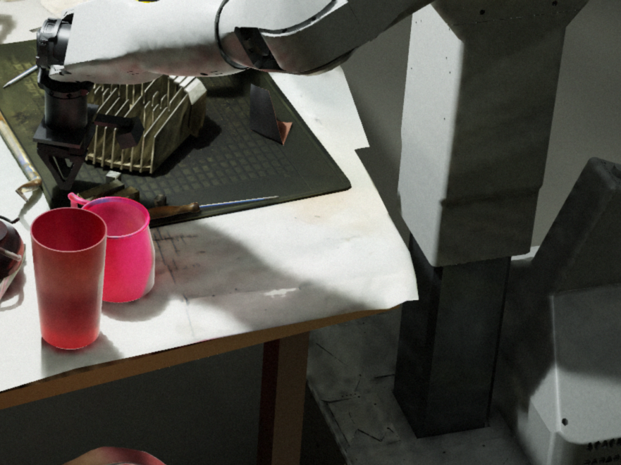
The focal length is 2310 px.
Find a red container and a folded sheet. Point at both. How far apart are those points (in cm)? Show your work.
Red container: at (70, 315), depth ≈ 290.1 cm
Folded sheet: at (259, 98), depth ≈ 335.9 cm
Difference in the image plane ≈ 40.5 cm
Depth difference = 335.9 - 290.1 = 45.8 cm
Straight-line distance = sqrt(difference in the image plane^2 + depth difference^2) = sqrt(40.5^2 + 45.8^2) = 61.1 cm
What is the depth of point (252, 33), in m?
2.773
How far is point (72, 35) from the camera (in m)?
2.986
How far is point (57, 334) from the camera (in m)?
2.925
